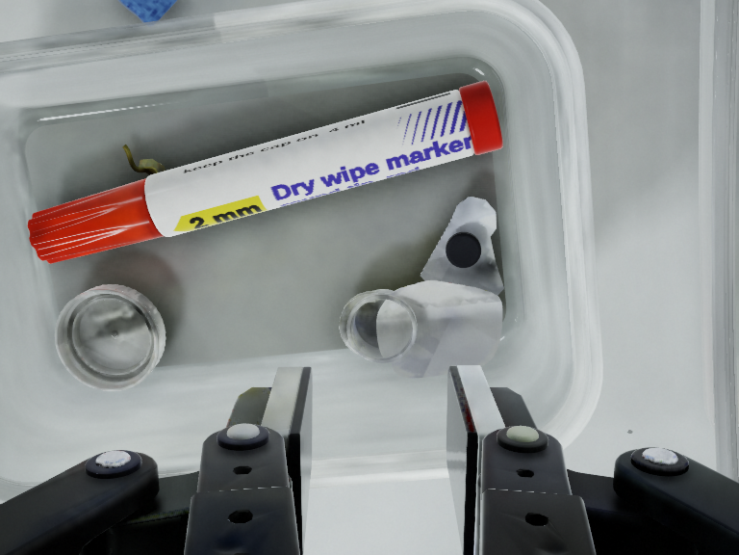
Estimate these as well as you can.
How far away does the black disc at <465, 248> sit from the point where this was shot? Roughly 0.240 metres.
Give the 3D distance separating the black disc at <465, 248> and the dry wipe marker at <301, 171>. roughly 0.051 metres
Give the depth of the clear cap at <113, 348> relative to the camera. Looks like 0.262 metres.
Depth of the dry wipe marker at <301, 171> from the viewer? The dry wipe marker at <301, 171> sits about 0.229 metres away.
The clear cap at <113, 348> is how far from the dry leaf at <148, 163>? Looks like 0.058 metres.
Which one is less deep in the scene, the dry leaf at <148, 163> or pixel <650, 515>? Pixel <650, 515>, it seems.
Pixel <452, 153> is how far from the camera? The camera is 0.228 metres from pixel <452, 153>.
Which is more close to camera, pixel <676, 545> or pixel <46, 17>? Pixel <676, 545> is closer.
